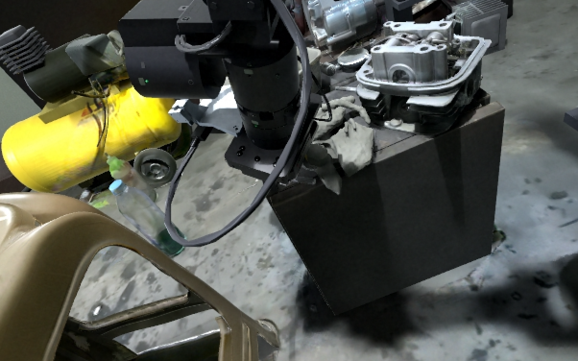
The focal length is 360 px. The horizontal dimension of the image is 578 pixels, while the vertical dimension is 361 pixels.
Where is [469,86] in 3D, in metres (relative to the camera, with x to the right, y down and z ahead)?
(0.217, -0.112, 0.426)

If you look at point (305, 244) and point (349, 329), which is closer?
point (305, 244)

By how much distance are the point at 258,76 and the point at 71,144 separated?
1.021m

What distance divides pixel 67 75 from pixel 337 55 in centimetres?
79.6

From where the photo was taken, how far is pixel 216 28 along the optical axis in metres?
0.219

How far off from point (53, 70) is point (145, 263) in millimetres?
590

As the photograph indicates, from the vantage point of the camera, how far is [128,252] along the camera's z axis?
0.969m

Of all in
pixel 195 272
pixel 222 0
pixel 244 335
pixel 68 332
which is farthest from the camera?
pixel 195 272

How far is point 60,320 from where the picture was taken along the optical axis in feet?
0.914

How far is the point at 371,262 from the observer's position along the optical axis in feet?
1.872

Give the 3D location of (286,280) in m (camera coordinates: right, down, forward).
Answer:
(-0.005, 0.209, 0.743)

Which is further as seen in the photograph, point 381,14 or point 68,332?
point 381,14

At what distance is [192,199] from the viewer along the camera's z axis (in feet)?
3.406

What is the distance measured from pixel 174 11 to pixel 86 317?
85.9 cm

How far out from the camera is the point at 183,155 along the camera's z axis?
122.4cm

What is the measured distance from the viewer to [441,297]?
618 millimetres

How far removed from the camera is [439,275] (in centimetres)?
64.6

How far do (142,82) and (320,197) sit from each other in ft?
0.830

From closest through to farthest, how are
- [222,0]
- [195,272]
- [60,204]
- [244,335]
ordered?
[222,0], [60,204], [244,335], [195,272]

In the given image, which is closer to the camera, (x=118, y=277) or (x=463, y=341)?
(x=463, y=341)

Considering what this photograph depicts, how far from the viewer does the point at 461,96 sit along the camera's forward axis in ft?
1.315

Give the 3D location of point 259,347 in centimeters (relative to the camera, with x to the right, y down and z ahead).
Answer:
(-5.5, 31.0, 66.5)

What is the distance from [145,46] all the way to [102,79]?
0.868 meters
